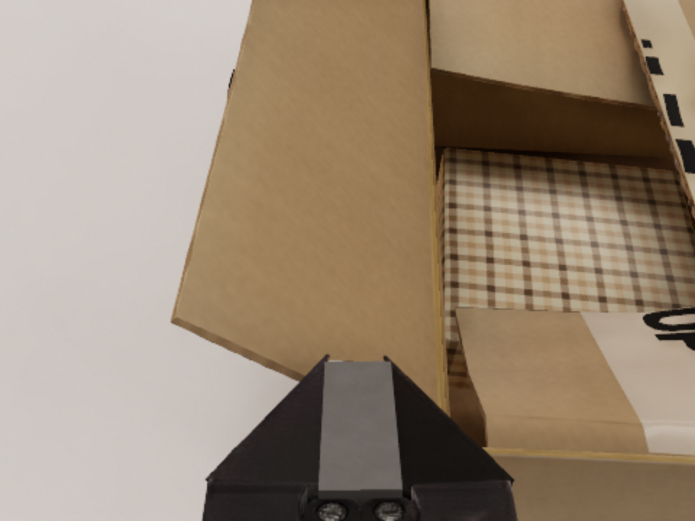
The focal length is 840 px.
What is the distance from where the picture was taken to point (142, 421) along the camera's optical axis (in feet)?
0.988

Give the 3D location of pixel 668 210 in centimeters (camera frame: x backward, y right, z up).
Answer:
(-34.1, 13.0, 2.0)

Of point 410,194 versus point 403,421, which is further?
point 410,194

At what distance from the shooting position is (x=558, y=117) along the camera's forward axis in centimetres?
38.9

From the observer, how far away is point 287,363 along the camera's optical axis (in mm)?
168

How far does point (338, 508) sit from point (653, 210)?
0.261 metres

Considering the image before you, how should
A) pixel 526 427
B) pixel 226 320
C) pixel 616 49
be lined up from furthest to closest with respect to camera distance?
1. pixel 616 49
2. pixel 526 427
3. pixel 226 320

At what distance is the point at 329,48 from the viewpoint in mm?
236

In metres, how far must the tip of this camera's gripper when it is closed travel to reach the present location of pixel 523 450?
0.048

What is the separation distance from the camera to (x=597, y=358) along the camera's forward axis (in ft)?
0.751

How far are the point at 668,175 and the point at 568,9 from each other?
0.278 ft

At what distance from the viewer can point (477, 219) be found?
1.085 feet

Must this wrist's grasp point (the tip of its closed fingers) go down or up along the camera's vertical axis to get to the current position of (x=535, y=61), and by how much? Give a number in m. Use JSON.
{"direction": "up", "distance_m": 0.104}

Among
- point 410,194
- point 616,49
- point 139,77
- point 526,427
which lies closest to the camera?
point 526,427

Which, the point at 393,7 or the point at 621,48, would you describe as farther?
the point at 621,48

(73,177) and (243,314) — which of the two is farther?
(73,177)

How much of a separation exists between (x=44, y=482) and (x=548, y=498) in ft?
0.562

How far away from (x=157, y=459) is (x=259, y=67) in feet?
0.494

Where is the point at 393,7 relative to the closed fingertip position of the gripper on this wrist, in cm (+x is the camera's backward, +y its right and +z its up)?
(-12.5, 1.3, 11.6)

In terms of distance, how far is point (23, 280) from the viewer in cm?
34.0

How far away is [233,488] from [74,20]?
399mm

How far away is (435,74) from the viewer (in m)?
0.371

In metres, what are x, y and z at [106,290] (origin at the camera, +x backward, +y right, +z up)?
(-0.339, -0.097, -0.012)

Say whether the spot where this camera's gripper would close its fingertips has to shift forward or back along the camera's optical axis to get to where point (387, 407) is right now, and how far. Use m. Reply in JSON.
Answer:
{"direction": "back", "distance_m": 0.018}

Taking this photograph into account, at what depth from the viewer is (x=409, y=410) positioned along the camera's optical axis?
0.456ft

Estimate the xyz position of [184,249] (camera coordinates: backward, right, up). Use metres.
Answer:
(-0.357, -0.069, 0.005)

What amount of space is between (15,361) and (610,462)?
0.728 ft
